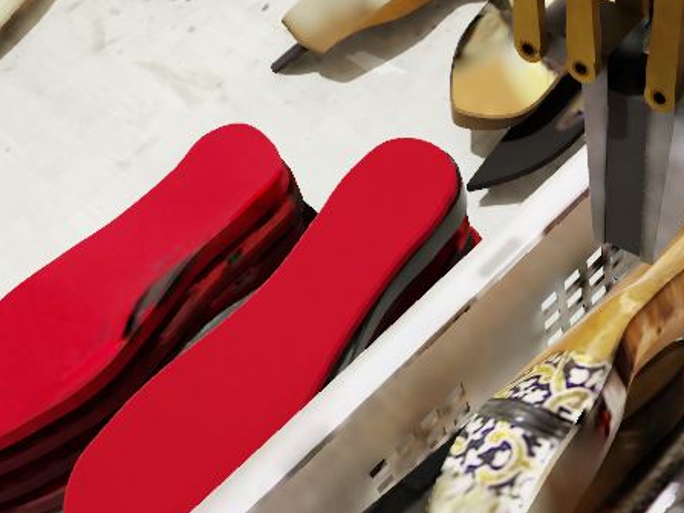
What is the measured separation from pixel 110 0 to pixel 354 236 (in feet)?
1.216

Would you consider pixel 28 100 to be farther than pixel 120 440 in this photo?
Yes

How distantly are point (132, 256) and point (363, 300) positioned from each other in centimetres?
13.4

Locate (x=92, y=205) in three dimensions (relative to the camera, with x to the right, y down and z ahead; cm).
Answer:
(-14.9, -3.0, 77.9)

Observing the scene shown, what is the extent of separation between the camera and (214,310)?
0.666 meters

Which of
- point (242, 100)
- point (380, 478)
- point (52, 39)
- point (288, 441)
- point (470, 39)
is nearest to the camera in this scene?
point (288, 441)

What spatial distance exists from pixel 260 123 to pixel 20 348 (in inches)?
9.03

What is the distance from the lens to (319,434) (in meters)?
0.499

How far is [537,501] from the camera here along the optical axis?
0.458 m

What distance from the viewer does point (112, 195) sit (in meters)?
0.781

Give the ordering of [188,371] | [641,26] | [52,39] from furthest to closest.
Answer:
[52,39] → [188,371] → [641,26]

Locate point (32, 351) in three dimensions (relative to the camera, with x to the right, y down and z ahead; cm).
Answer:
(-14.8, 4.5, 62.7)

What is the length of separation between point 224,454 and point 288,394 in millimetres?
37

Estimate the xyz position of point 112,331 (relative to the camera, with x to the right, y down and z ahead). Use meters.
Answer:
(-0.109, 0.036, 0.623)

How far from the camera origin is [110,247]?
0.648 meters

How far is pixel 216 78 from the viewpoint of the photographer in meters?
0.819

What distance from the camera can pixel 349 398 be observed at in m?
0.505

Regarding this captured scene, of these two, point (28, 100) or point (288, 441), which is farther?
point (28, 100)

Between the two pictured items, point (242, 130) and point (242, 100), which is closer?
point (242, 130)

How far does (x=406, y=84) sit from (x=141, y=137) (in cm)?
16.6

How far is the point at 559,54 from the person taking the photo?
38.7cm

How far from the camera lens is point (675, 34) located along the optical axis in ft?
1.135

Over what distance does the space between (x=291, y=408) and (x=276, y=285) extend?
0.061 m
